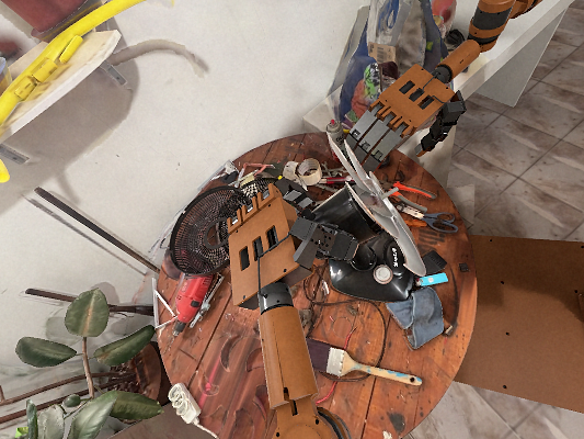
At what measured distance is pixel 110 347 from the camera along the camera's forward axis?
2.753 feet

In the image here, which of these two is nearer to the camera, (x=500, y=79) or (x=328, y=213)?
(x=328, y=213)

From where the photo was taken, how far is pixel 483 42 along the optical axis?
1.915 ft

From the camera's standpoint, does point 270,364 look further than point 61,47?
No

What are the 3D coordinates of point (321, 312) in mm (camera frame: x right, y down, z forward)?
(85, 266, 723)

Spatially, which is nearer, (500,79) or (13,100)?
(13,100)

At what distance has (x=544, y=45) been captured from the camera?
51.20 inches

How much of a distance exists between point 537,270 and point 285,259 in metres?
1.168

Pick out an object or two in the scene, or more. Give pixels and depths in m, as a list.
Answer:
- wooden paint brush [319,356]: 0.663 m
- yellow curved tube [69,36]: 0.494 m
- pliers [410,188]: 0.786 m
- black small brush [438,263]: 0.678 m
- silver fan blade [385,215]: 0.417 m
- red electric drill [190,306]: 0.803 m

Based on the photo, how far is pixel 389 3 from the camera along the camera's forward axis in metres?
1.021

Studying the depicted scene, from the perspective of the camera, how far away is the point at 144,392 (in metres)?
1.198

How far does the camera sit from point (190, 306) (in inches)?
31.63

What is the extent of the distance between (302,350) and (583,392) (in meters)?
1.141

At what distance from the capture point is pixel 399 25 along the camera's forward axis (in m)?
1.118

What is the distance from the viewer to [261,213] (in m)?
0.391

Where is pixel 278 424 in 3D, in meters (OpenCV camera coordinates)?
(-0.012, 0.192, 0.238)

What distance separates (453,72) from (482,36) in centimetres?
9.7

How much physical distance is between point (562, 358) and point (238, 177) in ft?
4.319
